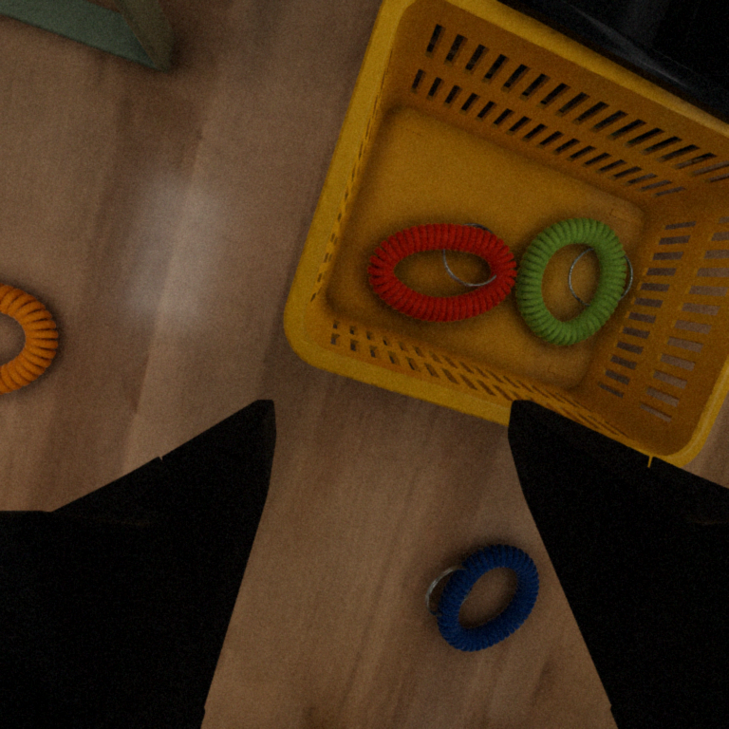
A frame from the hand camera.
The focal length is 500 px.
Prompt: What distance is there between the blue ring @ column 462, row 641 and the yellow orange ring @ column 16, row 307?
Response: 9.3 inches.

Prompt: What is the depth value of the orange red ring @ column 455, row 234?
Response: 8.1 inches.

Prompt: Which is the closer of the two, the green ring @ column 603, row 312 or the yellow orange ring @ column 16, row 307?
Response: The yellow orange ring.

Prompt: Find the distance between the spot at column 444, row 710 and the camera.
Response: 10.1 inches.

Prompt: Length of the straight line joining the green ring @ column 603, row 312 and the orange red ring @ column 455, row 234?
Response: 2.8 inches.

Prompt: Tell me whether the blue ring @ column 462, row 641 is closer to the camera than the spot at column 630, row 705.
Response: No.

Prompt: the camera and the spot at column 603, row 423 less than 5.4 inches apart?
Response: No.

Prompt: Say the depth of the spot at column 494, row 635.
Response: 9.4 inches.

